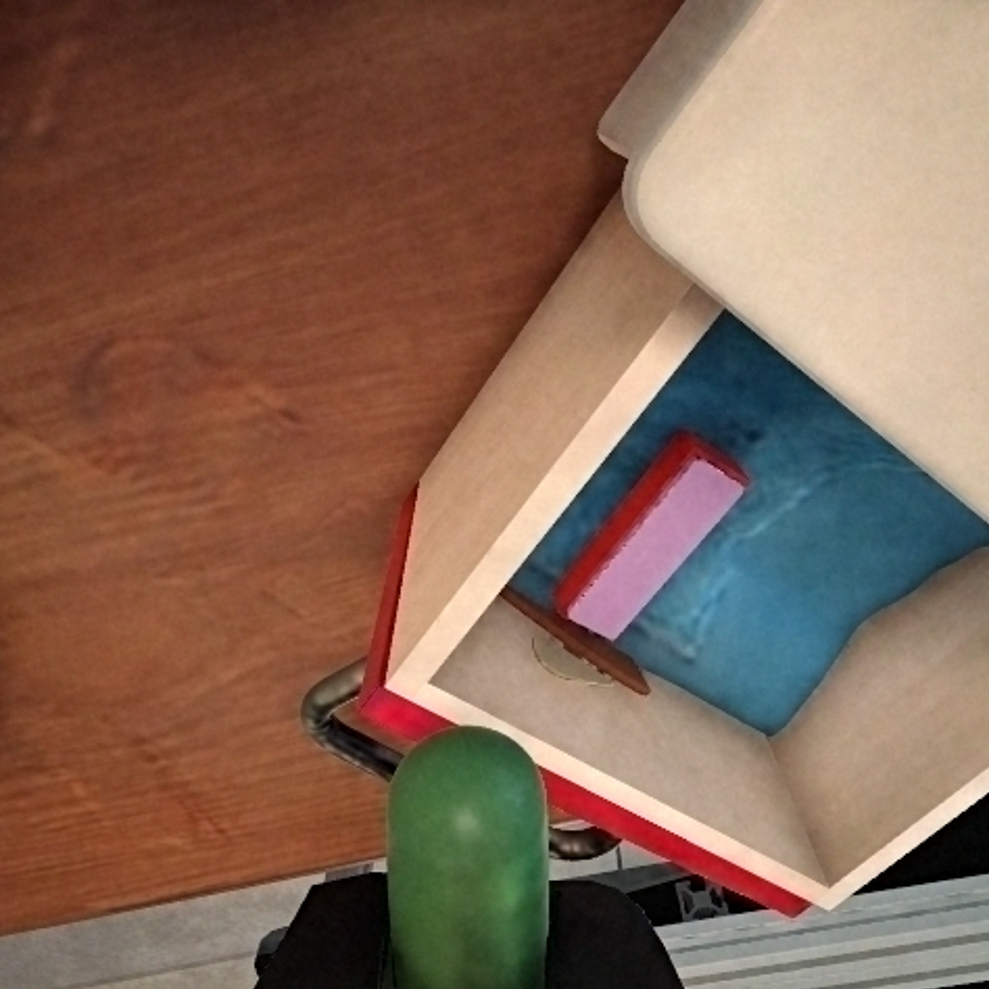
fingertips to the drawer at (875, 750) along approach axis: 2.2 inches
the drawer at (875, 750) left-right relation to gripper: Right
